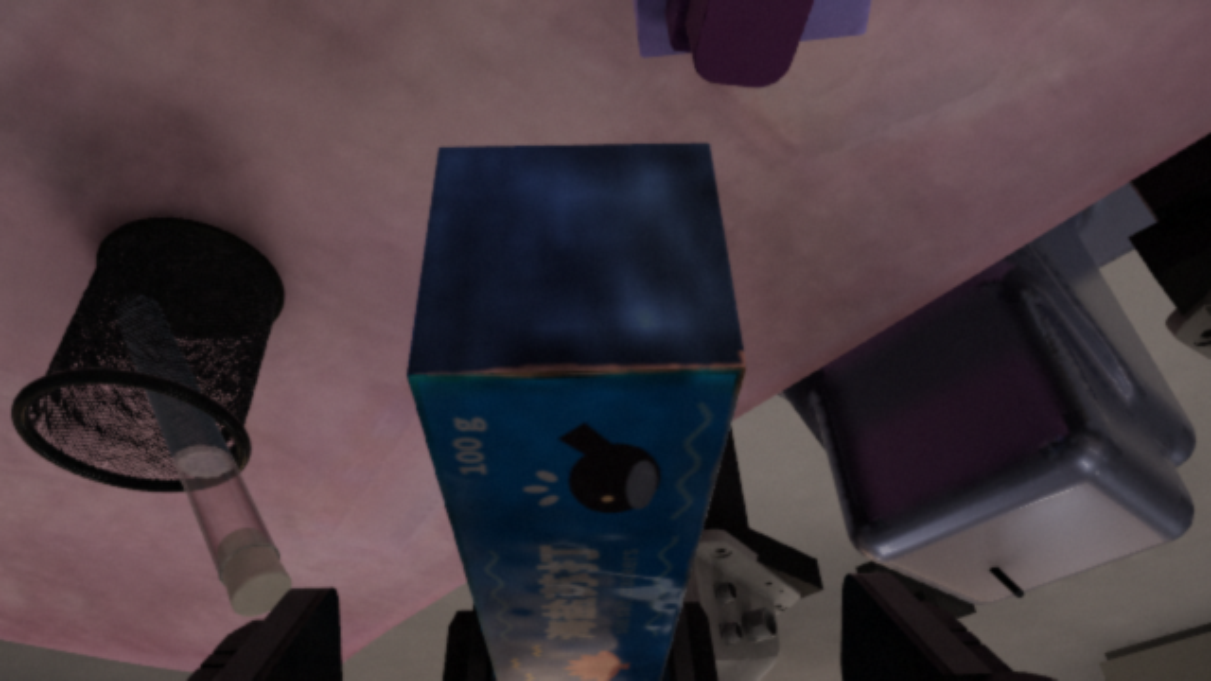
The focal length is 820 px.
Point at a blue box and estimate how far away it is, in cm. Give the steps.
Pixel: (593, 246)
Endpoints: (418, 412), (733, 412)
Size in pixels = 733 − 418 = 315 px
Physical size ≈ 4.9 cm
Distance = focal length × physical size / size in pixels = 820 × 4.9 / 315 = 12.8 cm
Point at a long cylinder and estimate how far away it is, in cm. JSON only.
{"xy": [203, 445], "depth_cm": 31.9}
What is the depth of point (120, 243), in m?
0.38
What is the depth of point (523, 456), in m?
0.14
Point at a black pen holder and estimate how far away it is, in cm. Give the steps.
Pixel: (163, 260)
Endpoints: (118, 487), (177, 217)
Size in pixels = √((177 − 118)² + (487 − 217)²) = 276 px
Physical size ≈ 12.6 cm
Distance = focal length × physical size / size in pixels = 820 × 12.6 / 276 = 37.4 cm
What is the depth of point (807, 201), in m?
0.39
